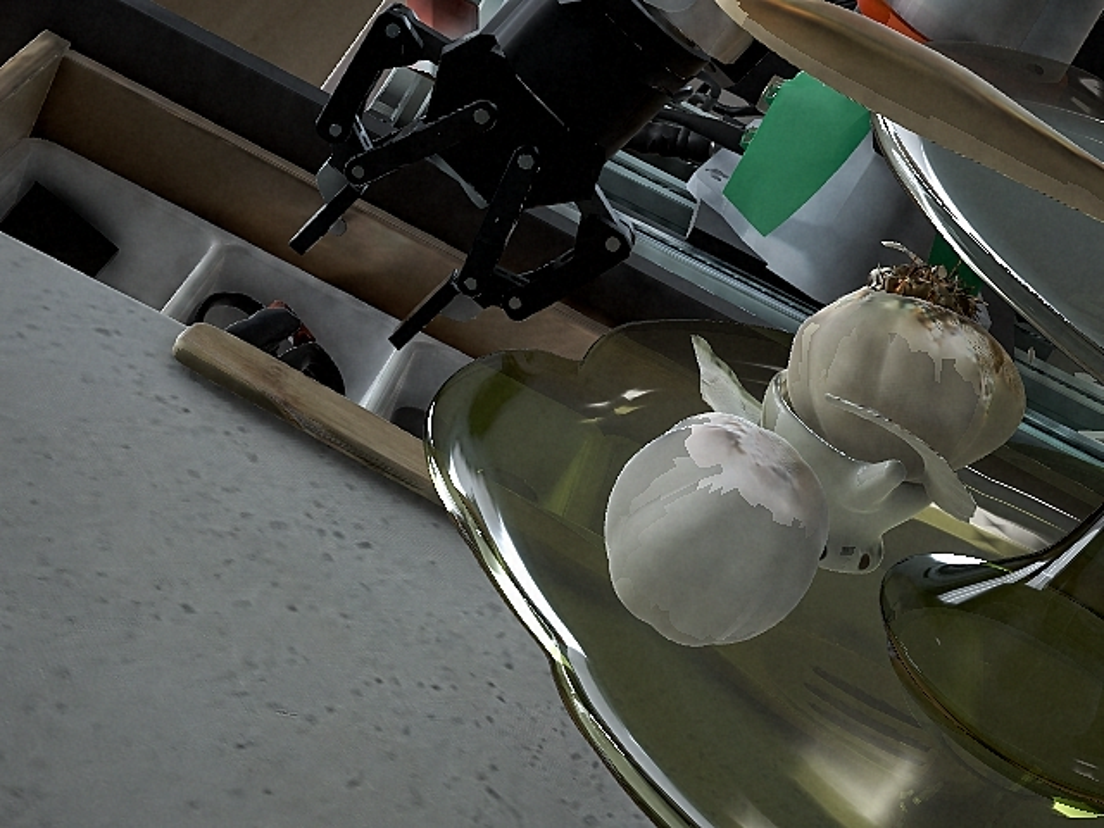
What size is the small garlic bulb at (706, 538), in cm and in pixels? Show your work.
True size ≈ 5.1 cm
Edge pixels: (631, 613), (795, 450)
Size in the image = √((795 - 631)² + (613 - 450)²) = 231 px
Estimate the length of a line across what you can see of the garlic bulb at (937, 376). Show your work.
True size ≈ 5.6 cm
Edge pixels: (821, 310), (1020, 424)
Size in the image = √((1020 - 821)² + (424 - 310)²) = 229 px
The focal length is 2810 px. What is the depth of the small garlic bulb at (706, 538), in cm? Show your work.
Distance from the camera = focal length · true size / size in the image = 2810 · 5.1 / 231 = 62.0 cm
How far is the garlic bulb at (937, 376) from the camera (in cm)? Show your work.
Distance from the camera = focal length · true size / size in the image = 2810 · 5.6 / 229 = 68.7 cm
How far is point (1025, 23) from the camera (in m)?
1.455
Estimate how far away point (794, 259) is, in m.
1.517
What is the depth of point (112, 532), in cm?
77.7
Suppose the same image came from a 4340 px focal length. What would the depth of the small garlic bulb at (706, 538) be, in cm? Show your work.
Distance from the camera = focal length · true size / size in the image = 4340 · 5.1 / 231 = 95.8 cm
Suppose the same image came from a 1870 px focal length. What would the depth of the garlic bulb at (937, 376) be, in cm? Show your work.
Distance from the camera = focal length · true size / size in the image = 1870 · 5.6 / 229 = 45.7 cm
